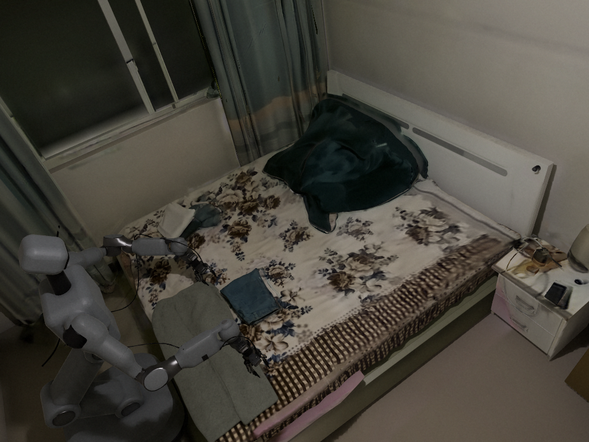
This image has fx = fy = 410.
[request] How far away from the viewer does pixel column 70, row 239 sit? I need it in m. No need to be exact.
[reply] ~2.9 meters.
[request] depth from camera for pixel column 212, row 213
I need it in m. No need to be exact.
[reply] ~2.9 meters.
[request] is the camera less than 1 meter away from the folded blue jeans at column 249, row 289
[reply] No.
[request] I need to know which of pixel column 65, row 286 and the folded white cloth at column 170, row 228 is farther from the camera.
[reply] The folded white cloth at column 170, row 228.
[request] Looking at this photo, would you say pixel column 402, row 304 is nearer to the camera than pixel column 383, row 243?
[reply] Yes.
